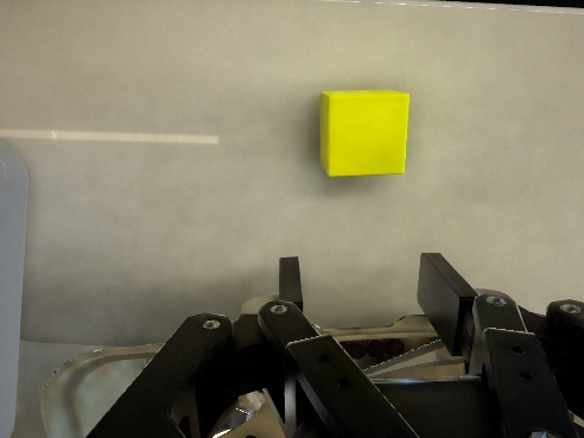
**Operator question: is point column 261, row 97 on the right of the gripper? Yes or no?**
no

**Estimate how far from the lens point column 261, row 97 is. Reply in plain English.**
Estimated at 0.171 m.

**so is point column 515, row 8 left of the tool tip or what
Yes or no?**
no

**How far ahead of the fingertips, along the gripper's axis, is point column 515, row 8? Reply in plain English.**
Roughly 0.027 m ahead of the tips.

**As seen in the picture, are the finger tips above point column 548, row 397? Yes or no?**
Yes.

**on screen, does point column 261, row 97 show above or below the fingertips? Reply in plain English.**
In the camera image, point column 261, row 97 is above the fingertips.

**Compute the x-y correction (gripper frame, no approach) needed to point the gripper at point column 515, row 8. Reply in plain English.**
You'd move 0.061 m to the right and 0.097 m up.

